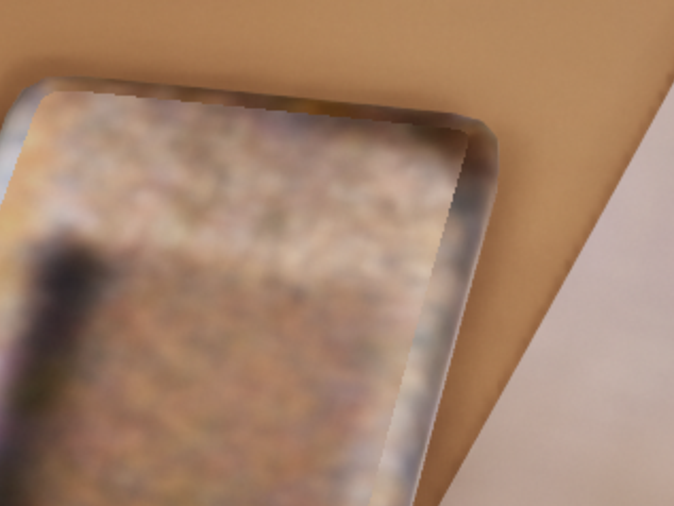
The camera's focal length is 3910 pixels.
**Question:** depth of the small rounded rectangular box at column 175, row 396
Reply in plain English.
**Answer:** I'd say 426 mm.

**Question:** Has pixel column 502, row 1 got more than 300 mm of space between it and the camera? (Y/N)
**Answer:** Y.

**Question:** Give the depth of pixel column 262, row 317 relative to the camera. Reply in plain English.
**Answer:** Estimated at 433 mm.

